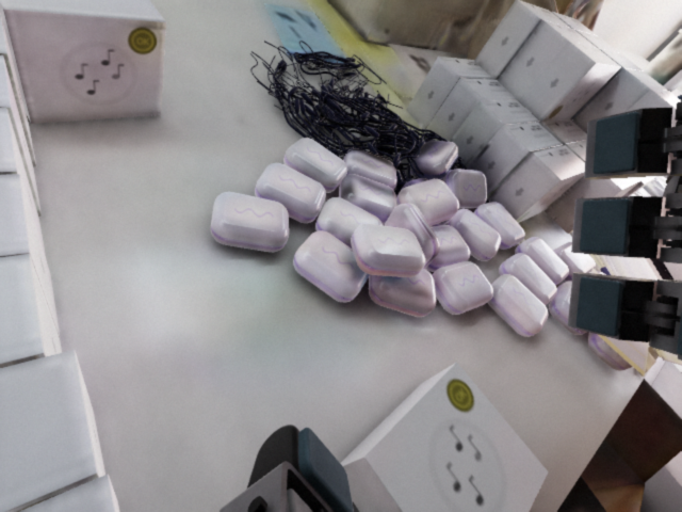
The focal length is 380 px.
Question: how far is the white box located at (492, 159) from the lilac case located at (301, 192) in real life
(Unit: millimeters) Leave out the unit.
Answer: 276

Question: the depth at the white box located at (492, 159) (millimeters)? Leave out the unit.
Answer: 482

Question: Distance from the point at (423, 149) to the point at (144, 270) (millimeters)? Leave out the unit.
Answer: 346

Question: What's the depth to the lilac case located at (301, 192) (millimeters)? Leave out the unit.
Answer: 344

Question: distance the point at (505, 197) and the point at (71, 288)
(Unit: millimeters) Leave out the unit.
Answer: 466

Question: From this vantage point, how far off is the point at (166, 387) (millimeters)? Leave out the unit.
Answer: 230

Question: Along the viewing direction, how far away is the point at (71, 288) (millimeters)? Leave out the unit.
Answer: 242

